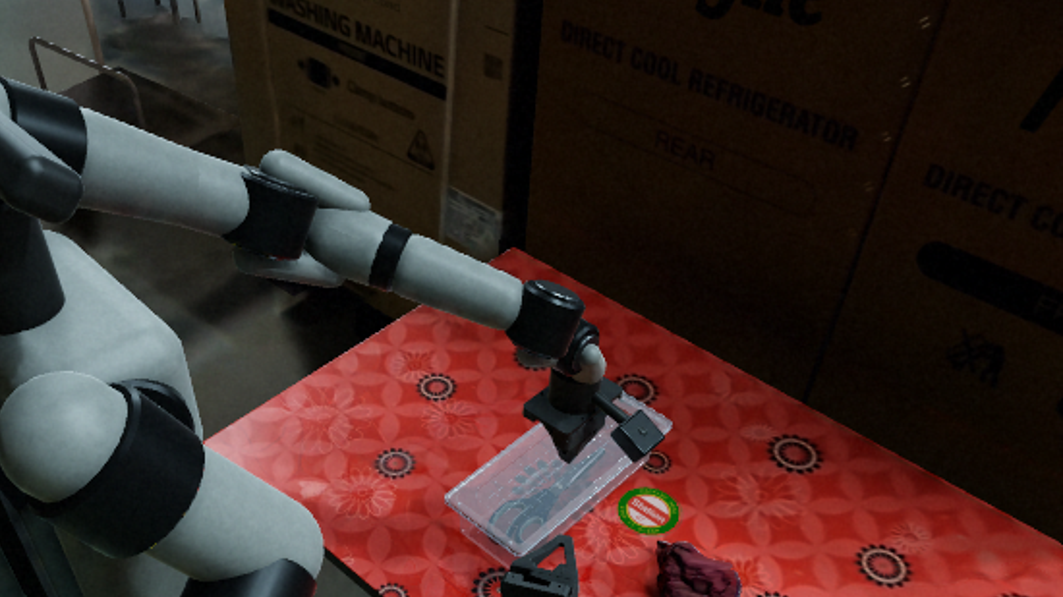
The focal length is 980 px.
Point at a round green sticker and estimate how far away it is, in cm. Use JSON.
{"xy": [642, 509], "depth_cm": 119.9}
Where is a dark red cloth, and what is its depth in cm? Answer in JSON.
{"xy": [710, 590], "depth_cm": 107.4}
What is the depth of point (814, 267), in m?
1.50
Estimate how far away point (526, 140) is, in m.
1.90
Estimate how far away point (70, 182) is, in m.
0.55
